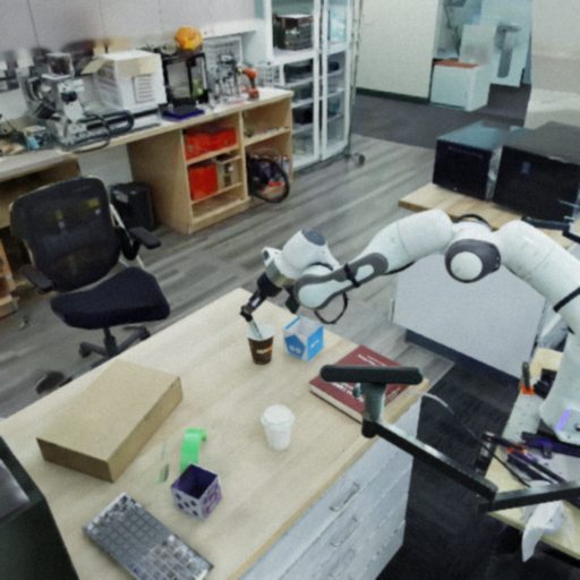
more remote of the paper cup at (265, 349) and pixel (463, 537) ... Pixel (463, 537).
more remote of pixel (121, 387) and pixel (487, 547) ... Pixel (487, 547).
more remote of the brown cardboard box at (88, 435) and the drawer at (389, 546) ... The drawer.
more remote of pixel (474, 534) and pixel (128, 426) ... Pixel (474, 534).
the drawer at (389, 546) ↔ the brown cardboard box at (88, 435) distance ... 1.1 m.
measured distance pixel (121, 387) to the paper cup at (265, 349) ... 0.4 m.
pixel (313, 471) depth ... 1.4 m.
spatial distance pixel (463, 537) to pixel (313, 471) ... 1.1 m.
